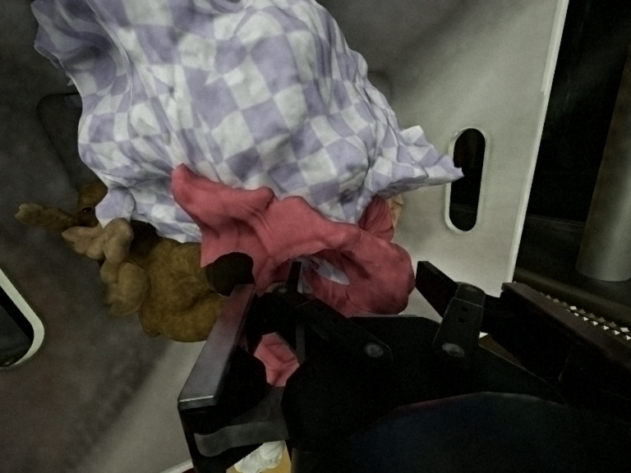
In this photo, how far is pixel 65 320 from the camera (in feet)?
0.551

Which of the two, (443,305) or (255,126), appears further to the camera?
(443,305)

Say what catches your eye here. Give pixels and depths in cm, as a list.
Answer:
- brown plush moose (172, 266): 15.8 cm

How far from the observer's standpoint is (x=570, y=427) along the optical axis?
3.0 cm

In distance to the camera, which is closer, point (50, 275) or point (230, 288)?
point (230, 288)

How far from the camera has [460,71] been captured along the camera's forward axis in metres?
0.185

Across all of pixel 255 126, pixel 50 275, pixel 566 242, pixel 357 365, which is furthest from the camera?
pixel 566 242

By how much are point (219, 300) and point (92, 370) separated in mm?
136

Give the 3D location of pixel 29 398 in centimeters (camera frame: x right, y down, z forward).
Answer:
(-18.8, 10.7, 13.6)

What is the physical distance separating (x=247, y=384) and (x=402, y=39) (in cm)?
28.1

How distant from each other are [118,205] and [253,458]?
0.417 metres

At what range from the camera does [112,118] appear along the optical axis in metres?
0.121

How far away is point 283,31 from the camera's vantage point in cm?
8.4

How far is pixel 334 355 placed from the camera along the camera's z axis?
0.072 meters

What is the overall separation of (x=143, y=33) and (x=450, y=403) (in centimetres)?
15.3

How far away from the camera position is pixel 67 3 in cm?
9.7

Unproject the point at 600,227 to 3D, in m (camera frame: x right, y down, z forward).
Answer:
(0.285, -0.009, 0.207)

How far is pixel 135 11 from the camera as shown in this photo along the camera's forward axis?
3.24 inches
